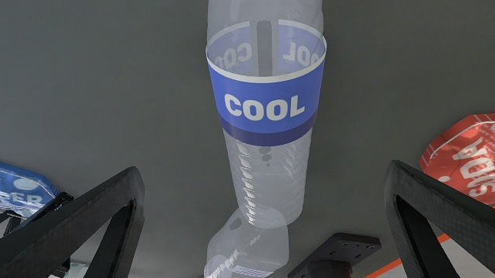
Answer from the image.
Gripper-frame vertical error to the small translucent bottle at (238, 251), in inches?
Move 7.0 inches down.
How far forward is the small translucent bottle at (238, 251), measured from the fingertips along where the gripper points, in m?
Looks like 0.074 metres.
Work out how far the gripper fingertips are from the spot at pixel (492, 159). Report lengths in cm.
Approximately 23.0 centimetres.
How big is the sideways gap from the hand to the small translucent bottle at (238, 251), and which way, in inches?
Estimate: 0.6 inches left.
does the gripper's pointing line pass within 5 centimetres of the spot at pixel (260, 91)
yep
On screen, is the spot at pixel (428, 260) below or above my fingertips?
In the photo, the spot at pixel (428, 260) is below the fingertips.
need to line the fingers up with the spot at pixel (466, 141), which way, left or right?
My answer: right.
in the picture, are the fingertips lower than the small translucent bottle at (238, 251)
Nope.
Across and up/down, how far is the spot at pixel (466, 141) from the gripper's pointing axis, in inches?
Move 6.6 inches right and 2.1 inches down.
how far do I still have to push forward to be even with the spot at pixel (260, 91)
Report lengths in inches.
The spot at pixel (260, 91): 1.2 inches.
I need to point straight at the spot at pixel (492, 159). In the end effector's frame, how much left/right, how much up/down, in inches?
Go 7.8 inches right and 2.8 inches down.
